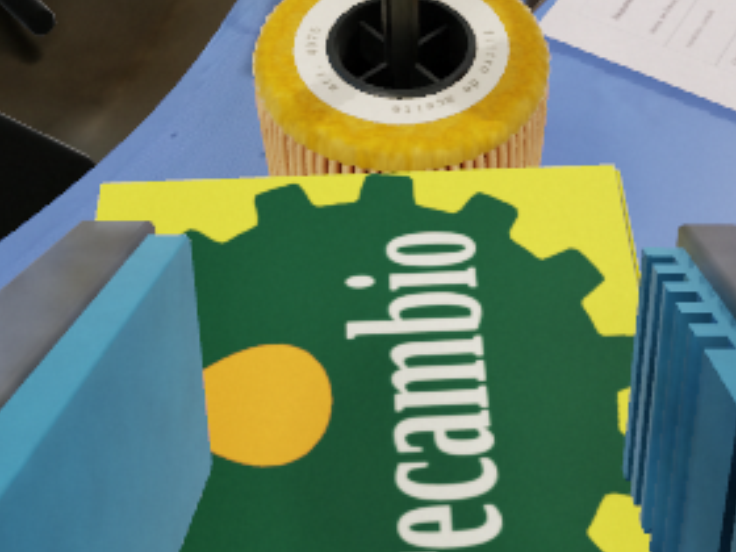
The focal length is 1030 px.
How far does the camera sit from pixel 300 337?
0.13 metres

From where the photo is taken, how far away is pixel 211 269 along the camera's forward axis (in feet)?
0.45

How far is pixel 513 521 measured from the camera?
114mm

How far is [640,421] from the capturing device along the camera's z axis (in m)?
0.08

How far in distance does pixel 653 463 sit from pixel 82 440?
0.136 feet

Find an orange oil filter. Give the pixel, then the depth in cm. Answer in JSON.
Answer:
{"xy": [327, 77], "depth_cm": 22.7}

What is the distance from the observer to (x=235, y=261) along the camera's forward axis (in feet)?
0.45

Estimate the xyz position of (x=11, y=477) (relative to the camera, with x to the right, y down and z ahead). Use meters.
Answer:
(-0.016, 0.009, 0.048)

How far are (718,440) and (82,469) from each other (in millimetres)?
36

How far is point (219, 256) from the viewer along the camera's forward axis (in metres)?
0.14

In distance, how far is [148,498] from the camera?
0.07 meters

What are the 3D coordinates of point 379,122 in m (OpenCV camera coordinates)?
(0.003, -0.031, 0.218)

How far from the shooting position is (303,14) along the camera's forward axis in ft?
0.79
